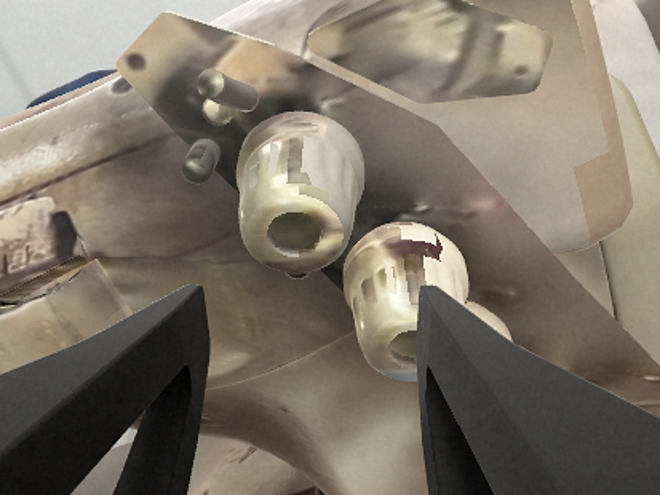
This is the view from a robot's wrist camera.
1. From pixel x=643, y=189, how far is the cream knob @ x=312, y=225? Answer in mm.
about 147 millimetres
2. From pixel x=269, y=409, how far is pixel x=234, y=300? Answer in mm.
about 50 millimetres
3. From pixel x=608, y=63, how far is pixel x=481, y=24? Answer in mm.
about 676 millimetres
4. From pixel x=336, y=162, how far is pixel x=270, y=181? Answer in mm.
about 17 millimetres
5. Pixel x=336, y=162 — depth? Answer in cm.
about 14.4 centimetres
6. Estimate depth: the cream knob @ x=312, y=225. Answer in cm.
about 13.9 centimetres
